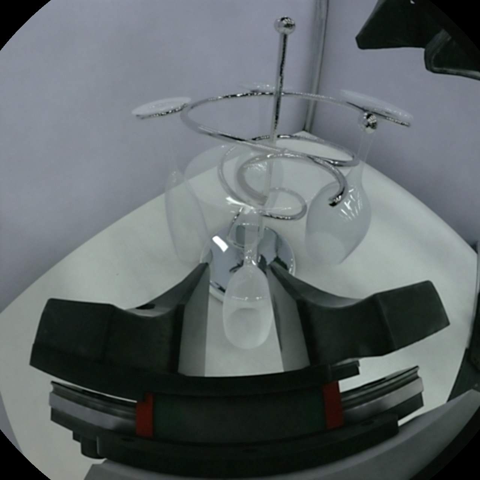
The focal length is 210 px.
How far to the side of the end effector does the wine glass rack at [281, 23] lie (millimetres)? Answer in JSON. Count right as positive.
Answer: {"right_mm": 33}
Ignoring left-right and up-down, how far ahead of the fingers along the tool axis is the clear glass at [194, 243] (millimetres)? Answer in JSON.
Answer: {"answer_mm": 92}
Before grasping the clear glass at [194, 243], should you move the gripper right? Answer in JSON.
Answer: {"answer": false}
